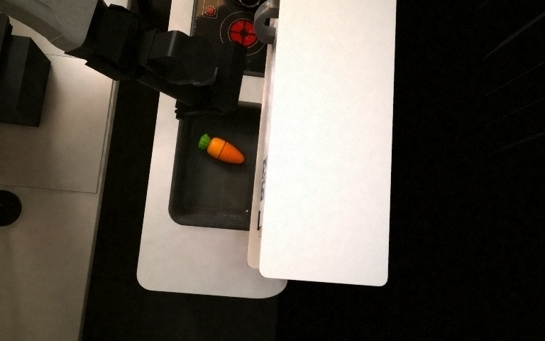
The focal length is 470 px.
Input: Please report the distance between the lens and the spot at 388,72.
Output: The spot at 388,72 is at a depth of 19.5 inches.
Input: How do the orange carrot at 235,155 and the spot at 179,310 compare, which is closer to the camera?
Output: The orange carrot at 235,155 and the spot at 179,310 differ in depth, and the closer of them is the orange carrot at 235,155.
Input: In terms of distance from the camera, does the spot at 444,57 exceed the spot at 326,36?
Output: yes
